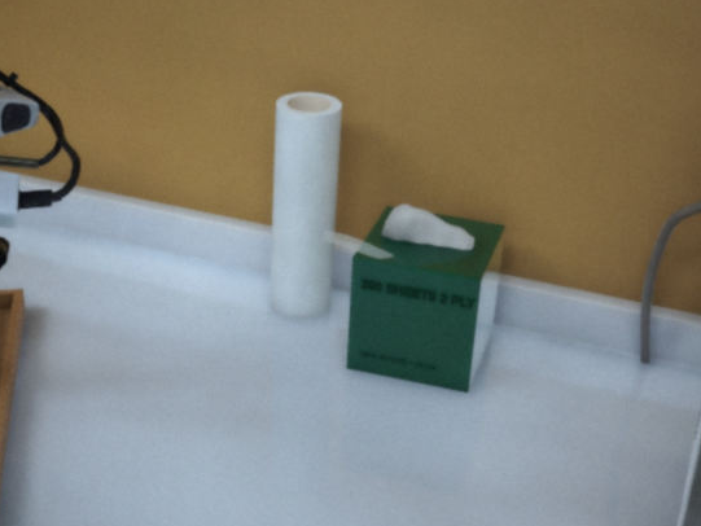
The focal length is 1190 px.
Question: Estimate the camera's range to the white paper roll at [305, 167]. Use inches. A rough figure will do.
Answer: Around 43 inches.

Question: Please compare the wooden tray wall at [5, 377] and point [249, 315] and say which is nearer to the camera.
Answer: The closer one is the wooden tray wall at [5, 377].

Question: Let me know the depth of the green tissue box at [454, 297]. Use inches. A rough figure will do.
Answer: Depth: 40 inches.

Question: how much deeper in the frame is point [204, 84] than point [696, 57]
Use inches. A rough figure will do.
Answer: Point [204, 84] is 7 inches farther back.

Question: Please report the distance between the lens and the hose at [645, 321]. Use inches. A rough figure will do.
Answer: I'd say 43 inches.

